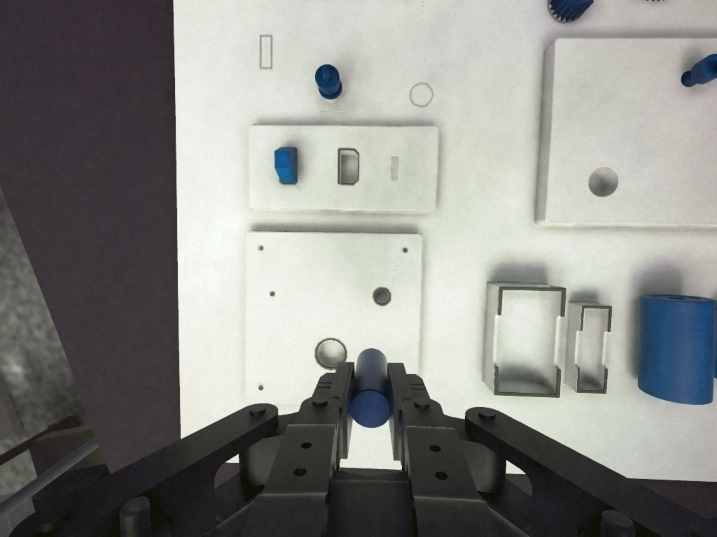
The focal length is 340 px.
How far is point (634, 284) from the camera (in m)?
0.218
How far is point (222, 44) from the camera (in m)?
0.216
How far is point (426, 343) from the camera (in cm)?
22.5
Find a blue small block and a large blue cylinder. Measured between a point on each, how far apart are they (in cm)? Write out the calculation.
Blue small block: pixel (285, 170), depth: about 19.8 cm
Large blue cylinder: pixel (667, 377), depth: about 19.4 cm
Gap across the image: about 24.7 cm
Depth gap = 19.8 - 19.4 = 0.4 cm
Total distance = sqrt(gap across the image^2 + depth gap^2) = sqrt(24.7^2 + 0.4^2) = 24.7 cm
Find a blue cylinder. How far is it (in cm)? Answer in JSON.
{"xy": [367, 409], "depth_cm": 12.9}
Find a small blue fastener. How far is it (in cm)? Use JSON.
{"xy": [702, 67], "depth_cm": 18.2}
